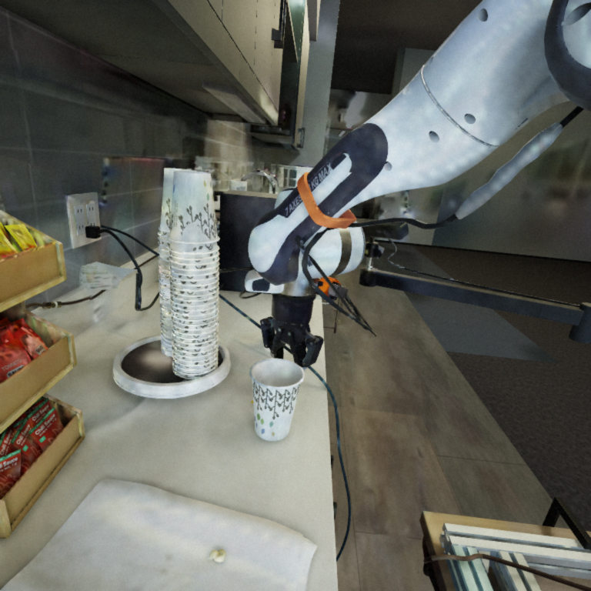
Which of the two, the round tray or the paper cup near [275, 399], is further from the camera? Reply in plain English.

The round tray, I'd say.

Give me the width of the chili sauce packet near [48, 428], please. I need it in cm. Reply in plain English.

Around 3.2 cm, I'd say.

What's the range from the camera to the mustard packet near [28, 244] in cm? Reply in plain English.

The mustard packet near [28, 244] sits about 43.1 cm away.

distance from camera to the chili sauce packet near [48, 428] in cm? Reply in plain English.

I'd say 49.6 cm.

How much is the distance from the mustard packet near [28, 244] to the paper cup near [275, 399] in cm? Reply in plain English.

Around 38.2 cm.

